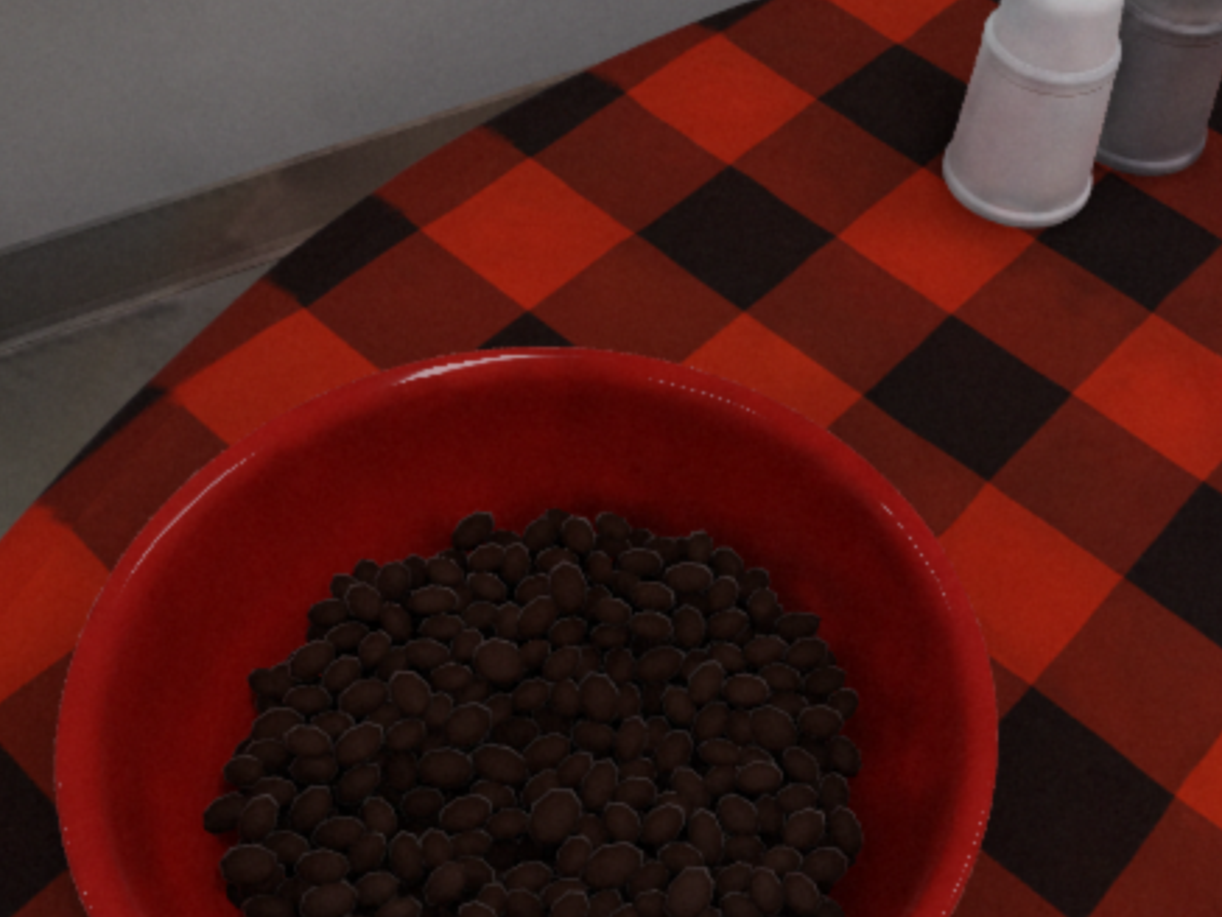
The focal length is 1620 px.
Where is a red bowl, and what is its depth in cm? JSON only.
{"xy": [443, 457], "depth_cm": 34.1}
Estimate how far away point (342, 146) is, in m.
1.384
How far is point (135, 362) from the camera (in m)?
1.335
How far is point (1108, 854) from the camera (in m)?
0.342
